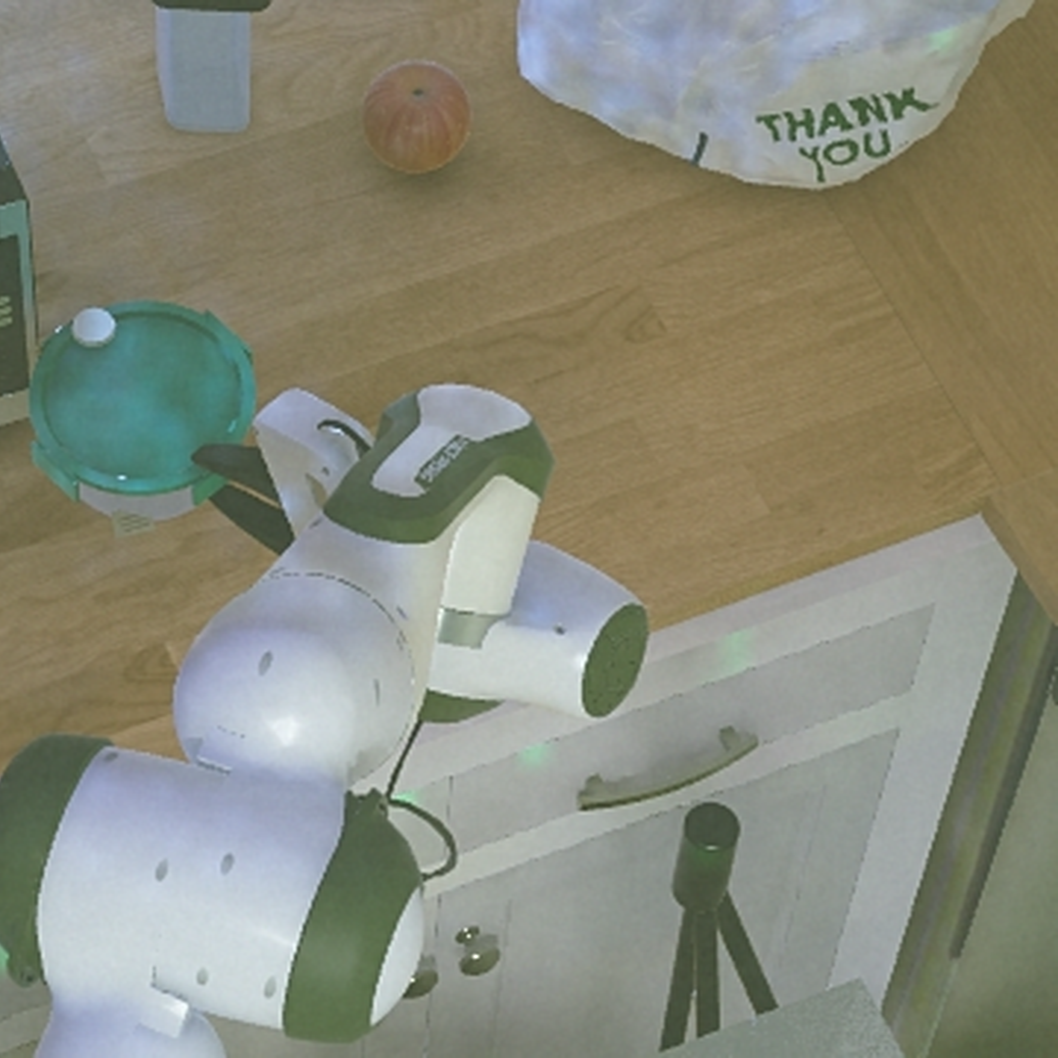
> Need depth of the drawer located at [703, 747] from the camera. Report lengths in meters.
Around 2.77 m
> The apple located at [421, 127] width, in meters?
Around 0.08 m
> Where along the depth axis is the apple located at [421, 127], counting from the camera, in meters?
Around 2.76 m
